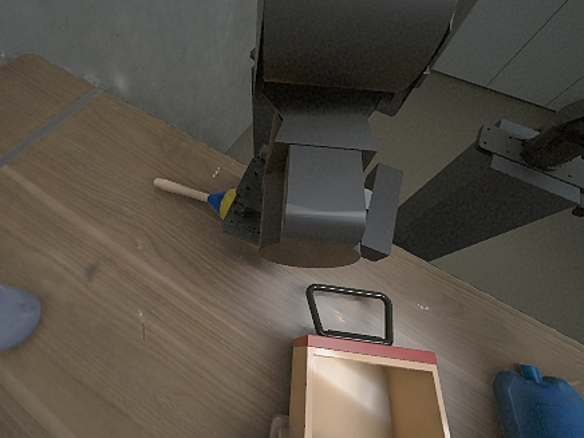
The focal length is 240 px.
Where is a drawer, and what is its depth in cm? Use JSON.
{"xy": [331, 409], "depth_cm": 25.6}
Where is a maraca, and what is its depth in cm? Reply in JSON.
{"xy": [221, 201], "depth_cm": 32.2}
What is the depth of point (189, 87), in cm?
97.4
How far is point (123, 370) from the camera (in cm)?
27.7
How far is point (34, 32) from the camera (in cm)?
51.4
